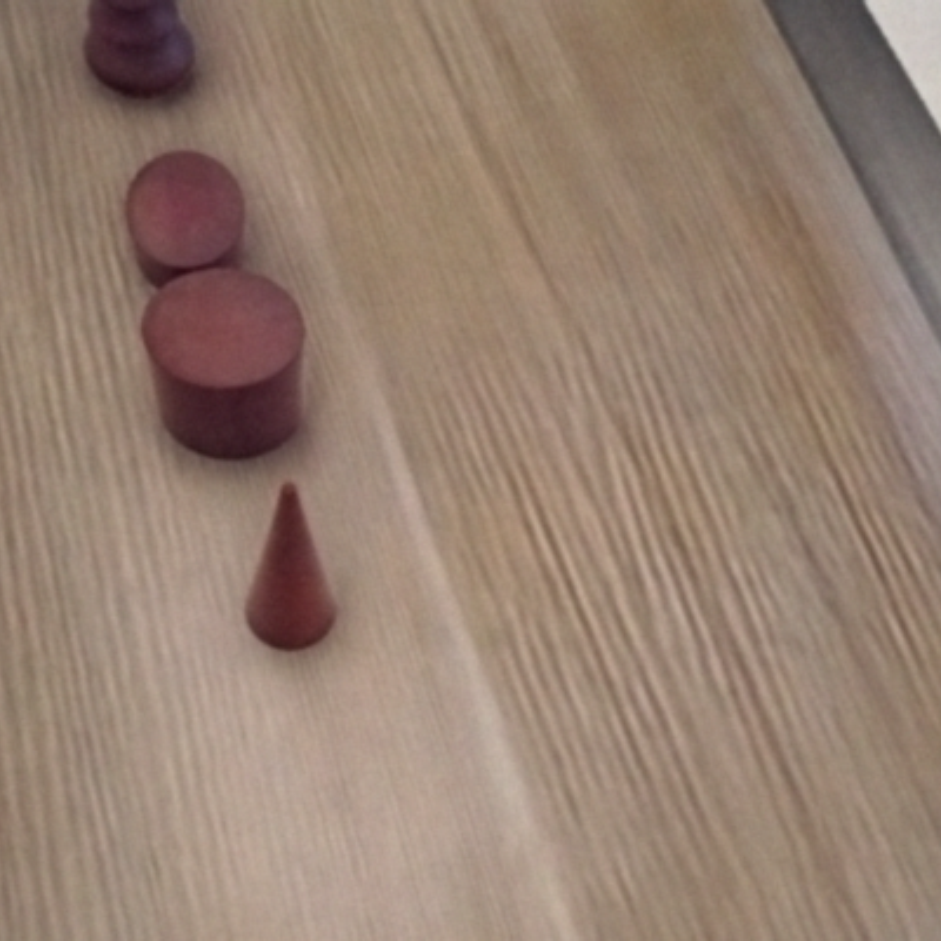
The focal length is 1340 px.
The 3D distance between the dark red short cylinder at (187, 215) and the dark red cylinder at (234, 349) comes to 65 millimetres.
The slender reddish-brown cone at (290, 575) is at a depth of 316 millimetres.
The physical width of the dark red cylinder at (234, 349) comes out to 39 millimetres.
